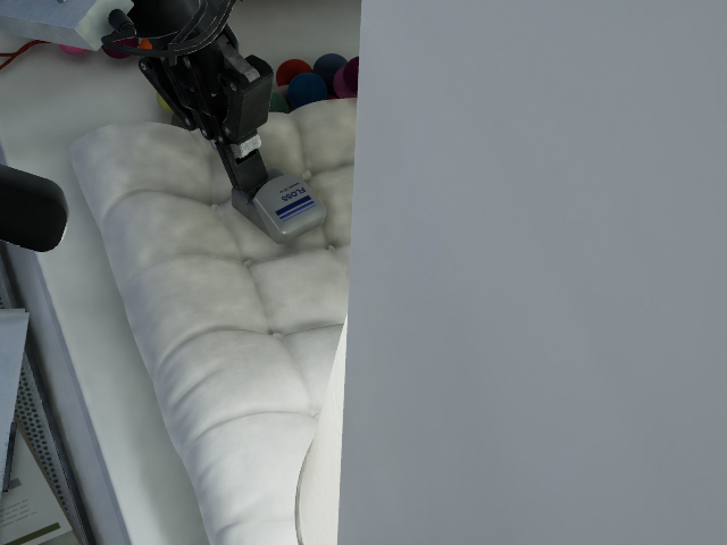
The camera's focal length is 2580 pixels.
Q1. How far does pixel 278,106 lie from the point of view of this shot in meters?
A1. 1.79 m

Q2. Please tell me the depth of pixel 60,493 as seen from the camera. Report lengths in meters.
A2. 1.85 m

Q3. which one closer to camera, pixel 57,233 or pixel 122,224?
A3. Pixel 57,233

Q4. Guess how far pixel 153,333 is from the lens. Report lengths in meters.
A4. 1.61 m

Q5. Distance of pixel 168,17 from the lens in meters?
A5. 1.58 m

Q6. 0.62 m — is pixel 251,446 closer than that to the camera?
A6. Nope

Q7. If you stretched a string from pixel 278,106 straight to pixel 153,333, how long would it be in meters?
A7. 0.25 m

